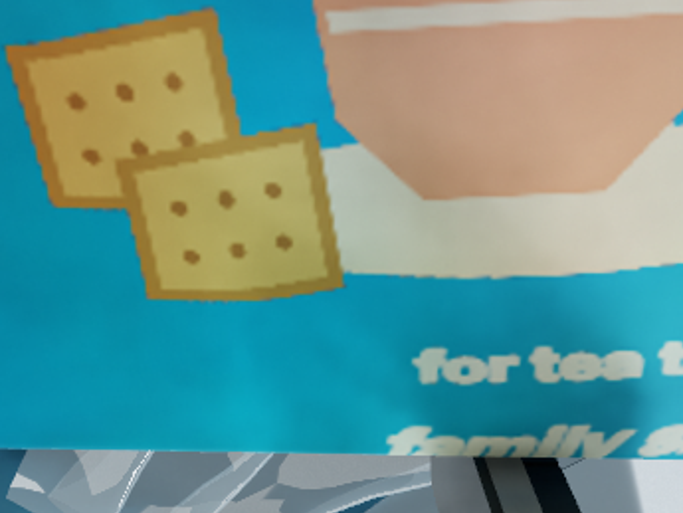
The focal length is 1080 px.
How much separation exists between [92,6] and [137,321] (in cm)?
4.0

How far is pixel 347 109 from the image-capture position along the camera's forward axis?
128mm

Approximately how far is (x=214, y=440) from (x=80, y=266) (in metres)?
0.031

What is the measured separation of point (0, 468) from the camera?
206 mm

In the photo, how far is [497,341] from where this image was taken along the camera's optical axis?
0.142m

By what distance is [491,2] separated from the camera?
12.4cm

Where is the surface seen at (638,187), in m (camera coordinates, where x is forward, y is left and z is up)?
(0.134, -0.035, 0.008)

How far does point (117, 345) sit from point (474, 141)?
52mm

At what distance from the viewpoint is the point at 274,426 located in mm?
145

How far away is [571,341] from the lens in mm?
143

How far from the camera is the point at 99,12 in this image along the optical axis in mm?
121

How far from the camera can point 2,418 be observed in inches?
5.60

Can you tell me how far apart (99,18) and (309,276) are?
40 millimetres

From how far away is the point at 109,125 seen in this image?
4.98 inches

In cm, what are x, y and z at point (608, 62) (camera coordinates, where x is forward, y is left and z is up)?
(12.8, -3.0, 2.2)

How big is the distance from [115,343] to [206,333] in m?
0.012

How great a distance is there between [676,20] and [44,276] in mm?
80

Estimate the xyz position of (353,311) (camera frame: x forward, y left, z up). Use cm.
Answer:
(13.9, -0.1, -0.7)
